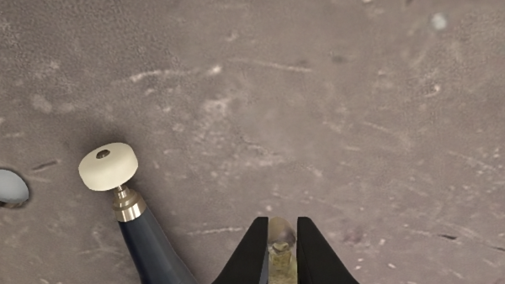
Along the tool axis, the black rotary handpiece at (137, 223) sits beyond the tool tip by 5 cm.
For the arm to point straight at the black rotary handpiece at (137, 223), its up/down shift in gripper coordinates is 4 cm down.
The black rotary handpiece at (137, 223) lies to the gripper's left.
